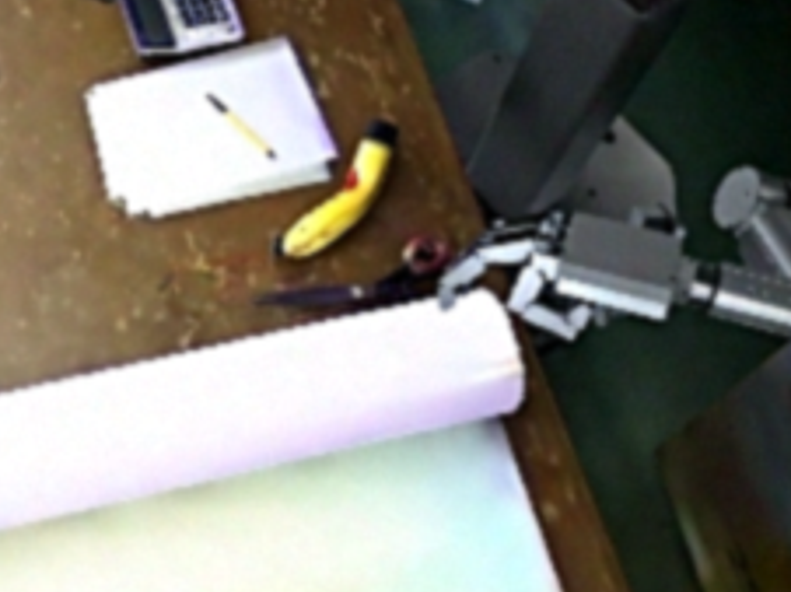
How long is the paper sheet at (173, 148) in reality? Answer in a sentence.
Answer: The longest visible dimension of the paper sheet at (173, 148) is 29 cm.
Camera distance of the paper sheet at (173, 148)? Answer in a sentence.
Answer: The range from the camera to the paper sheet at (173, 148) is 143 cm.
